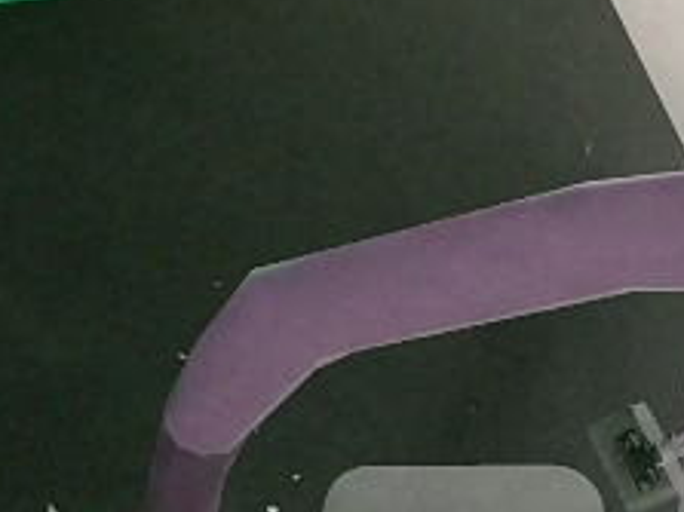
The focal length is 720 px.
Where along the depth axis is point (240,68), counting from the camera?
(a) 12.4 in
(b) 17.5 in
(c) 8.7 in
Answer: a
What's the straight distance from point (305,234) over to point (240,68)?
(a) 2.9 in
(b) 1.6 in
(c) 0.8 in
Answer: a
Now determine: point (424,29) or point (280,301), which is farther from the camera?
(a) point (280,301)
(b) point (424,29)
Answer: b
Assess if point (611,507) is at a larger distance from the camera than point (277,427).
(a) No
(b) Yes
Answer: b
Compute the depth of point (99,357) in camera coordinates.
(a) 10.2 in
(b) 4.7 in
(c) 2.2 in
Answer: a
